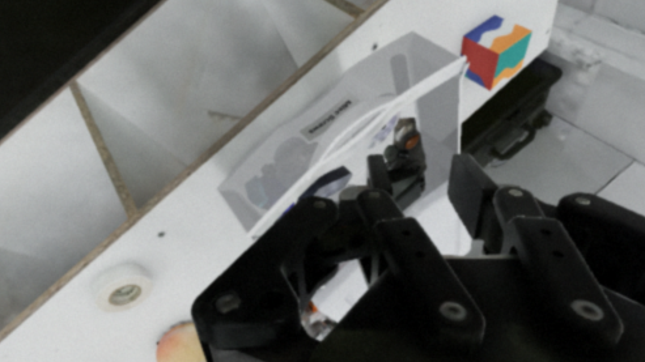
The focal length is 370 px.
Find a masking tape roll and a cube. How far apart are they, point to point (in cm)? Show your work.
Masking tape roll: pixel (109, 288), depth ~ 36.0 cm
Cube: pixel (486, 55), depth ~ 44.7 cm
Offset in the image plane ~ 48.8 cm
Depth offset = 44.7 - 36.0 = 8.7 cm
Distance = sqrt(offset in the image plane**2 + depth offset**2) = sqrt(48.8**2 + 8.7**2) = 49.6 cm
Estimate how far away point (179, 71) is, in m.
0.586
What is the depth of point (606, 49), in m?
1.139
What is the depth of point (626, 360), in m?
0.067
